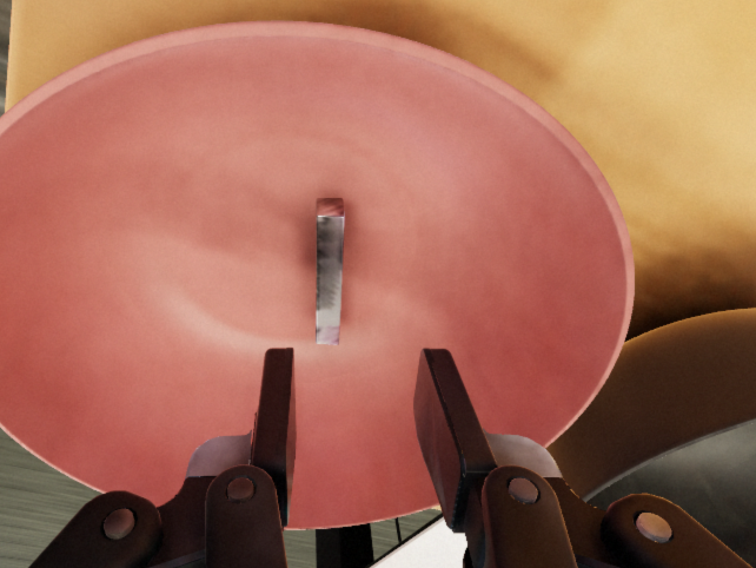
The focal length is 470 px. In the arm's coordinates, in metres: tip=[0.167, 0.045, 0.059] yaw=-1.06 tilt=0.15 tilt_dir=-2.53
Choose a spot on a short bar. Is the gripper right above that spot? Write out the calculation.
Short bar: at (330, 257)
Where the gripper would land: (342, 269)
Offset right in the image ≈ -0.004 m
Offset up in the image ≈ 0.005 m
Image right, in the arm's axes = (cos(yaw), sin(yaw)) = (cos(-1.06), sin(-1.06)) = (0.489, -0.872)
Image up, in the arm's axes = (-sin(yaw), cos(yaw)) = (0.872, 0.489)
Move = offset right × image right + offset up × image up = -0.004 × (0.489, -0.872) + 0.005 × (0.872, 0.489) = (0.002, 0.006) m
Target = tip + move = (0.167, 0.045) + (0.002, 0.006) = (0.169, 0.051) m
Distance to move = √(0.002² + 0.006²) = 0.006 m
Lined up (within 0.02 m)? 0.006 < 0.02, so yes
